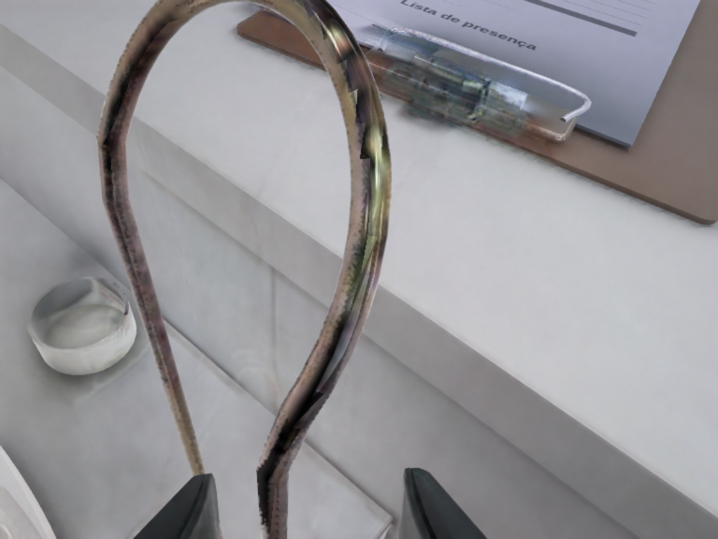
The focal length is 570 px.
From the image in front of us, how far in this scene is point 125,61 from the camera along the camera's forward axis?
0.078 m

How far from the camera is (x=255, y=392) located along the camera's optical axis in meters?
0.336

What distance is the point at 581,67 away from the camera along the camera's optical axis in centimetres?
29.5

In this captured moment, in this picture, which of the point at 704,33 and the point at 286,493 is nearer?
the point at 286,493

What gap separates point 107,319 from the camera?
363 millimetres

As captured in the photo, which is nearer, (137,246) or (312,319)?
(137,246)

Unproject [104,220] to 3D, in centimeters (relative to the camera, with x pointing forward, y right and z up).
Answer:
(34.1, -15.1, 2.9)

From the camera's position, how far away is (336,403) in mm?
272

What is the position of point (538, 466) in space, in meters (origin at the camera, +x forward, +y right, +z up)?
(0.194, 0.061, -0.066)

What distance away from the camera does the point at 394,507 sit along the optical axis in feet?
0.972

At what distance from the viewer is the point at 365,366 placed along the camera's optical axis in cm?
23.3

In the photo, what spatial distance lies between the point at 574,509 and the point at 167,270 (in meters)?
0.233

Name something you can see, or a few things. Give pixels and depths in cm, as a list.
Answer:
- gold wire cup holder [370,247]: 5.7 cm

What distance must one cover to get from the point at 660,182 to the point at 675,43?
13.2 cm

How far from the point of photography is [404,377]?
0.717 feet

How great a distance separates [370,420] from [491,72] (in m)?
0.177

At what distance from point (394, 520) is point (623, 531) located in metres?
0.147

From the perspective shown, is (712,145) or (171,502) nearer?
(171,502)
